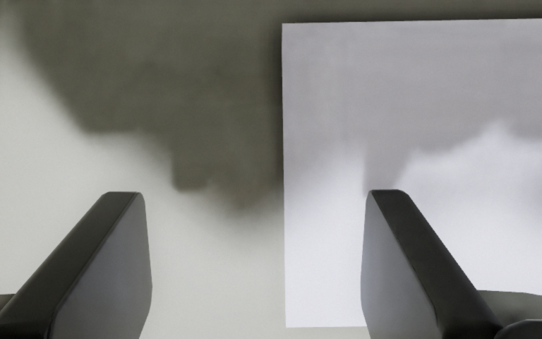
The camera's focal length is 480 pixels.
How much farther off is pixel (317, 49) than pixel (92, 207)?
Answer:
2.4 centimeters
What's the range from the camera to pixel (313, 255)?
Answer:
11.1 centimeters
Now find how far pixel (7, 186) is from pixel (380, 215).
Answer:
8.3 centimeters
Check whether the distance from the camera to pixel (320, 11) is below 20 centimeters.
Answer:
yep
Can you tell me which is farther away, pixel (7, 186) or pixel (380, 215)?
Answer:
pixel (7, 186)
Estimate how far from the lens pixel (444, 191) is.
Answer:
10.6 centimeters
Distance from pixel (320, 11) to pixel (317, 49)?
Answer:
0.9 centimeters
